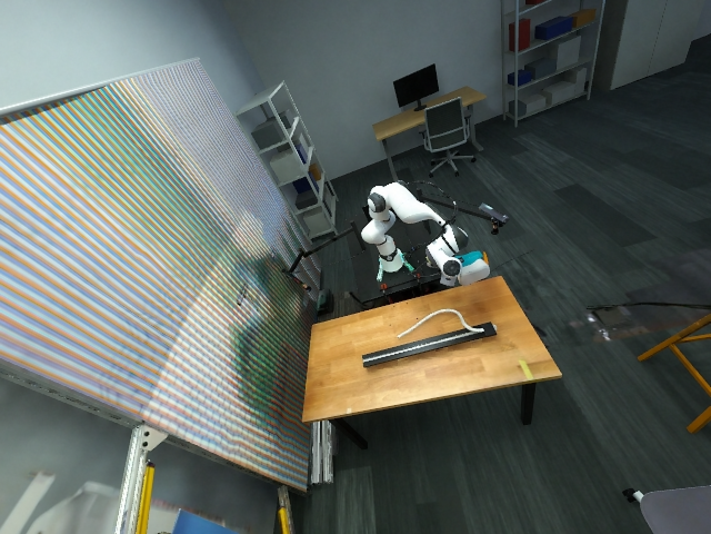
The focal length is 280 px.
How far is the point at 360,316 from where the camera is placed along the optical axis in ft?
5.814

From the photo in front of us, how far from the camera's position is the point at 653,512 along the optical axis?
0.954m

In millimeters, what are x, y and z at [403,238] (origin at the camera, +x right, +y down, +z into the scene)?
(369, -216, 2147)

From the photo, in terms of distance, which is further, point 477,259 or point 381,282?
point 381,282

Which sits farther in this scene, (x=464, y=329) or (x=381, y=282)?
(x=381, y=282)

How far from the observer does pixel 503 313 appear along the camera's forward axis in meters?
1.446

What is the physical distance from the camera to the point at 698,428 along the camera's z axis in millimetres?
1391

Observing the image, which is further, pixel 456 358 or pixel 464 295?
pixel 464 295

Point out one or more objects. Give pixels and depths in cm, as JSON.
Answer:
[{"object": "stool", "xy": [703, 323], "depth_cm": 133.1}, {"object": "long black rail", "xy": [416, 348], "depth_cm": 141.6}]

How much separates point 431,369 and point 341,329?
1.983 ft

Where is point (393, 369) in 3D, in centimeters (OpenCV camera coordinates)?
(19.7, 52.7, 144.1)

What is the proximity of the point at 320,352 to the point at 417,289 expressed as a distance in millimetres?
741

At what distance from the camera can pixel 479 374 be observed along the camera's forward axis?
1279 mm

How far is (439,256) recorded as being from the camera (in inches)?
46.41

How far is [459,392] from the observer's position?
1.256 meters

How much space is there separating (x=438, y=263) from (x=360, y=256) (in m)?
1.068

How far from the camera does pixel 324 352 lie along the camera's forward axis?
65.96 inches

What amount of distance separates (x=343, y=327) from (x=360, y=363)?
28.3 centimetres
